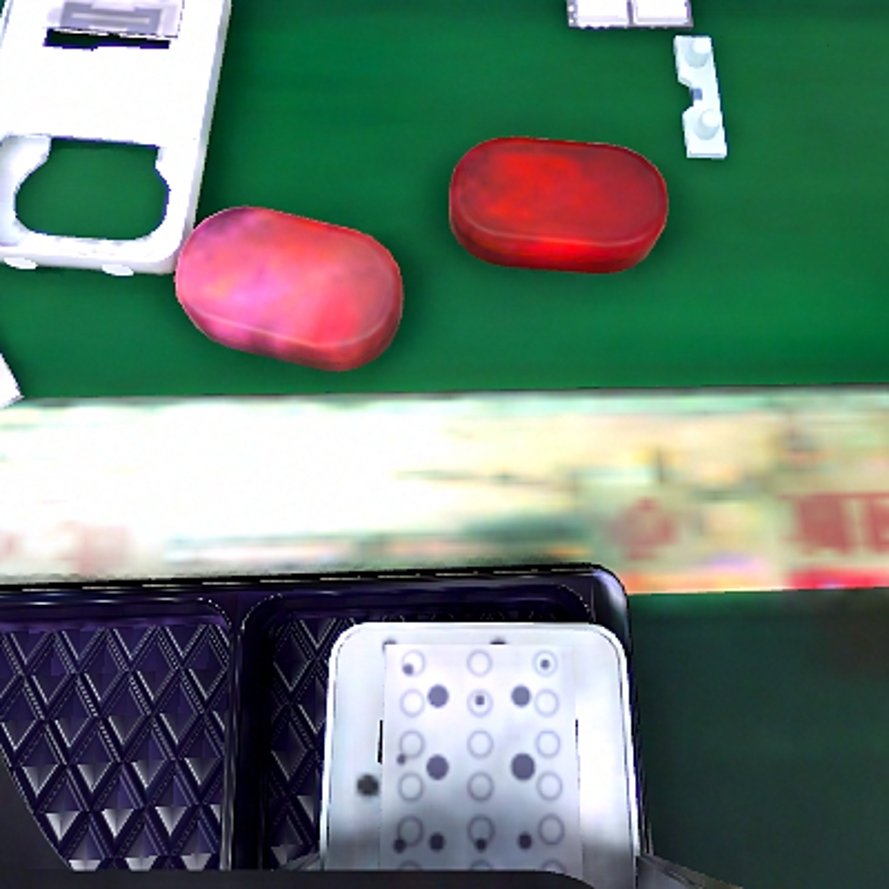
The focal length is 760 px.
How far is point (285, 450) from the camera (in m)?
0.194
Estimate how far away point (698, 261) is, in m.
0.214
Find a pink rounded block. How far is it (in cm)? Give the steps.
Pixel: (332, 283)
Endpoints: (178, 260), (401, 316)
Span in the image = sqrt((401 - 178)**2 + (316 - 260)**2) = 230 px
True span ~ 5.8 cm
Distance from the camera = focal length * true span / span in the image = 760 * 5.8 / 230 = 19.2 cm
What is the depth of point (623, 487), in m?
0.195
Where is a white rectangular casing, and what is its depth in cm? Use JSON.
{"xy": [358, 830], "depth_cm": 14.4}
